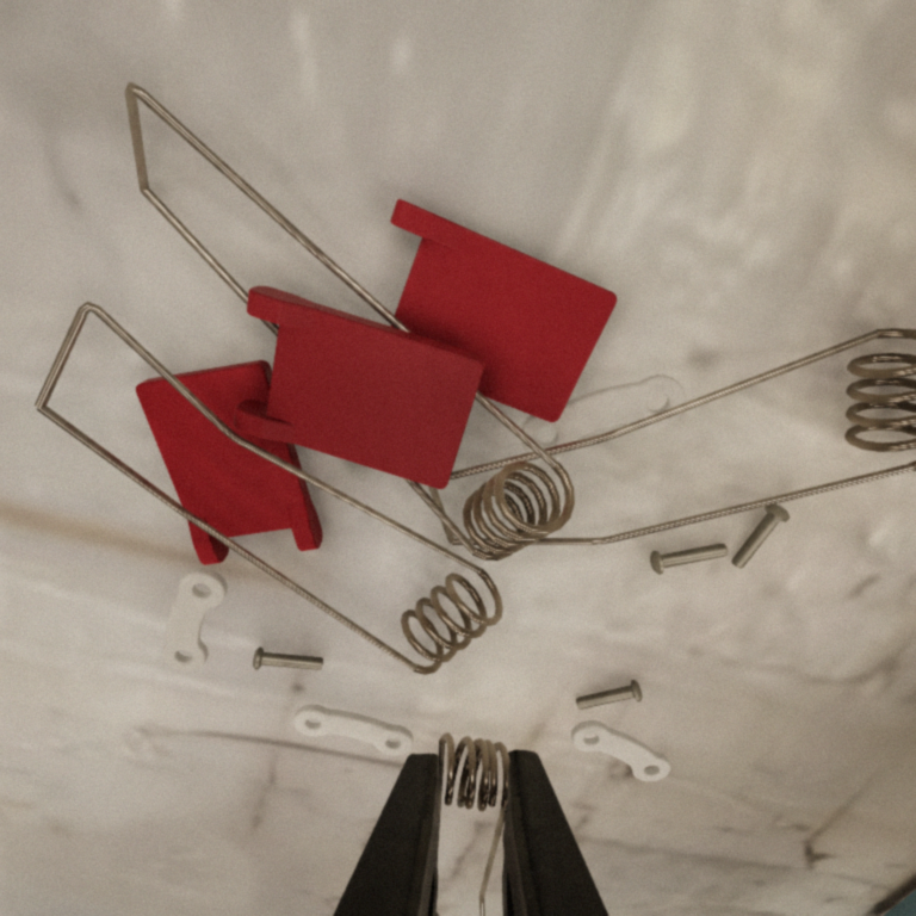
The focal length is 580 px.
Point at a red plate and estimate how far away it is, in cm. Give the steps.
Position in the image: (459, 286)
Edge pixels: (406, 281), (587, 361)
Apparent size = √((587 - 406)² + (361 - 281)²) = 198 px
Actual size ≈ 2.3 cm
Depth = focal length · actual size / apparent size = 580 · 2.3 / 198 = 6.7 cm
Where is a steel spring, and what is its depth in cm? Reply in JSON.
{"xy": [470, 763], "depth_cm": 8.5}
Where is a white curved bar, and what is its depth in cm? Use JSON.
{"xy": [613, 747], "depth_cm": 10.3}
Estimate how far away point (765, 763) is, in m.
0.108
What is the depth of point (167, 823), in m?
0.121
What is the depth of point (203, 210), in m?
0.066
